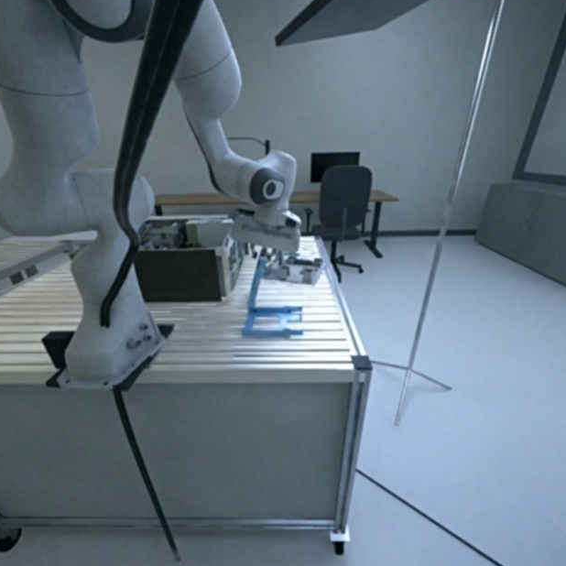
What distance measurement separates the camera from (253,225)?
754mm

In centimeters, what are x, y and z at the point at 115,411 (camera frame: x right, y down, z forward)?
(-42.3, 32.3, 68.3)

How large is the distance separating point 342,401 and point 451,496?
87.4cm

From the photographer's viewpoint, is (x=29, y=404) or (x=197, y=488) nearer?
(x=29, y=404)

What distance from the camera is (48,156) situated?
1.304ft

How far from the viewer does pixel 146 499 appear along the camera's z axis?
34.03 inches

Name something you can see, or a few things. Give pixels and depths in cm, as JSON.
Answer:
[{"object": "grey parts holder", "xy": [281, 266], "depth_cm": 100.4}, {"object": "empty blue drive caddy", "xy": [285, 318], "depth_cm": 76.5}]

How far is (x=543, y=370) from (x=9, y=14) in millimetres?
2489

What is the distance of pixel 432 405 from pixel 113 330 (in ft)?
5.15

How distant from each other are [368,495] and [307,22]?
5.297 feet

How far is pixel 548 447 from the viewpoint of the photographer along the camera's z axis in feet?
4.10

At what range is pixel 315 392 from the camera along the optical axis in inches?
25.44

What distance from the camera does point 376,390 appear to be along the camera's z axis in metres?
1.56

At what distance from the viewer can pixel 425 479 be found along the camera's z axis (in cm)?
114.0

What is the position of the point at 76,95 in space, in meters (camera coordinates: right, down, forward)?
(-0.289, -0.262, 0.374)

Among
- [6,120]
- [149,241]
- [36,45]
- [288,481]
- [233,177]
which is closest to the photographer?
[36,45]

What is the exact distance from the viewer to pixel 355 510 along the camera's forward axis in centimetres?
104.7

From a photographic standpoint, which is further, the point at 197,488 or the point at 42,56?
the point at 197,488
